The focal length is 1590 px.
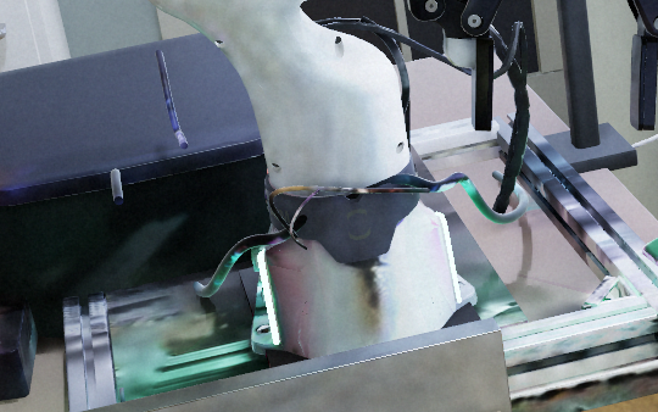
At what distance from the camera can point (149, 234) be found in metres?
1.417

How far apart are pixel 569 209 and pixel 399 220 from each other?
0.290 m

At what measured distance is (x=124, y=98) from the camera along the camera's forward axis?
1553mm

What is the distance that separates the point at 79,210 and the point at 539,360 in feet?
1.395

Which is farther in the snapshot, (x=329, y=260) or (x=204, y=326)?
(x=204, y=326)

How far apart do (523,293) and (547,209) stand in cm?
14.9

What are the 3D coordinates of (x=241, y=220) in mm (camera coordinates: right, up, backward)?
(-78, -13, -1429)

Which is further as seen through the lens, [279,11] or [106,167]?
[106,167]

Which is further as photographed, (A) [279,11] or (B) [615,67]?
(B) [615,67]

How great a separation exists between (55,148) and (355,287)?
37.5 centimetres

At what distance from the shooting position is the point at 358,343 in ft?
4.027

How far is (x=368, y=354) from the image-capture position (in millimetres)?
1051

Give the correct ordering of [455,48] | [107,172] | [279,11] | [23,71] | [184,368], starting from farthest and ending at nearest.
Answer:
[23,71] > [107,172] > [184,368] > [279,11] > [455,48]

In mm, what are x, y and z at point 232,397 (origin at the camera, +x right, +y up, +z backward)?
(-63, -125, -1036)

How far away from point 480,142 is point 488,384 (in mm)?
637

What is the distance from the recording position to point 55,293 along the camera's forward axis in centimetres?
143.3

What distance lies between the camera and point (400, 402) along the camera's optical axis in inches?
41.68

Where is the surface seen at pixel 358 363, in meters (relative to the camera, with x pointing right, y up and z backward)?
(0.020, -0.103, -1.043)

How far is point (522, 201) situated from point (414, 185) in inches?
9.86

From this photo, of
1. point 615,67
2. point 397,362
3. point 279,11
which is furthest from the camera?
point 615,67

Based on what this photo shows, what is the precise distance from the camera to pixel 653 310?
1254 mm

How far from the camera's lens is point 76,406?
125.2 cm

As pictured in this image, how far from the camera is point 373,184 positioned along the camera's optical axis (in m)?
1.194
